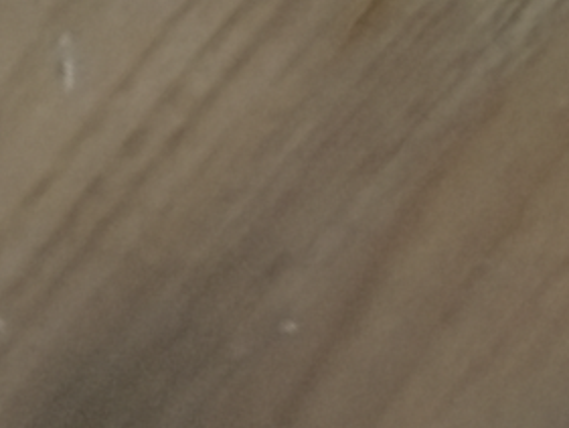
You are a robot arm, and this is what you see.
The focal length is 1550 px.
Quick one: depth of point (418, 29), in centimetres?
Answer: 24.9 centimetres.
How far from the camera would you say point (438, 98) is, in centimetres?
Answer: 24.7 centimetres.
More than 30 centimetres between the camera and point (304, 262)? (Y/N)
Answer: N.
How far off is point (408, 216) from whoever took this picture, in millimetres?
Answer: 243 millimetres.
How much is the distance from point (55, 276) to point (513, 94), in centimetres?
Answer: 7.8 centimetres.
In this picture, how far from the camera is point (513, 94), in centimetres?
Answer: 24.6 centimetres.
